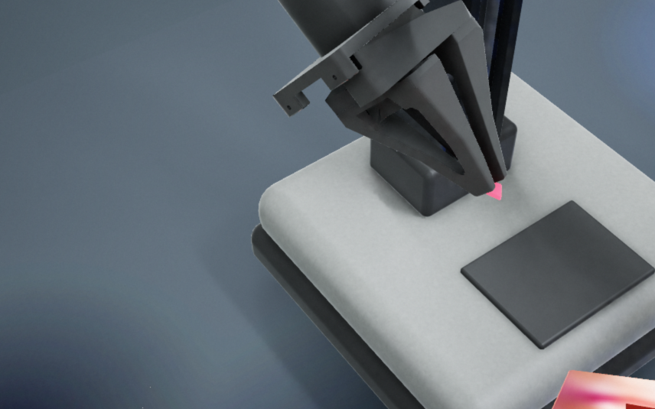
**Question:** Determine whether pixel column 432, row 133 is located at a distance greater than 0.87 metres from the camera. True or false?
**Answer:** False

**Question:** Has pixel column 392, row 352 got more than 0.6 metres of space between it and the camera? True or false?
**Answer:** True

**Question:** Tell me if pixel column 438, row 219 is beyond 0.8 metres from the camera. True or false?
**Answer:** True

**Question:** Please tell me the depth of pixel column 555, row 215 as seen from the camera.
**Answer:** Around 1.35 metres.

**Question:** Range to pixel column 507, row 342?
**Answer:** Estimated at 1.22 metres.

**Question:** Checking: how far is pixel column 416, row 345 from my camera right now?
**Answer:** Somewhere near 1.23 metres.

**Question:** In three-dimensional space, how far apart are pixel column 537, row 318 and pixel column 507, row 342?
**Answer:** About 0.05 metres.

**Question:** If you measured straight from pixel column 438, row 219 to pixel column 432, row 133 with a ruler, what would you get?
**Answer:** Best guess: 0.85 metres.

